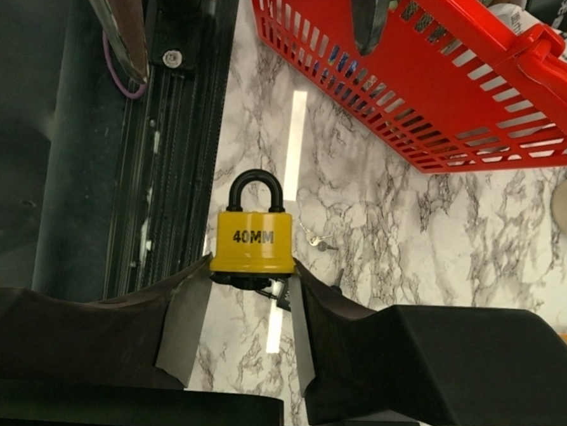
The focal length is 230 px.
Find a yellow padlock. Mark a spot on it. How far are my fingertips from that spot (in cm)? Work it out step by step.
Where the fingertips would meet: at (254, 252), depth ≈ 14.0 cm
Yellow padlock: at (239, 234), depth ≈ 12.7 cm
Forward = object depth - fingertip depth = 12.7 - 14.0 = -1.3 cm
Right of the fingertips ≈ -0.8 cm
Down from the fingertips ≈ -1.1 cm
Total distance = sqrt(forward^2 + right^2 + down^2) = sqrt((-1.3)^2 + (-0.8)^2 + (-1.1)^2) = 1.9 cm
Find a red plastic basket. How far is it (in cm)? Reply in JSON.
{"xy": [563, 89], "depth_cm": 15.9}
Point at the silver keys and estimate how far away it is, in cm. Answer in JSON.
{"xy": [312, 236], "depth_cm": 39.4}
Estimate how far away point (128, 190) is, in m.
0.39
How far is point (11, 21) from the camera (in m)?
0.37
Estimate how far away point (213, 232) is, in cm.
39.3
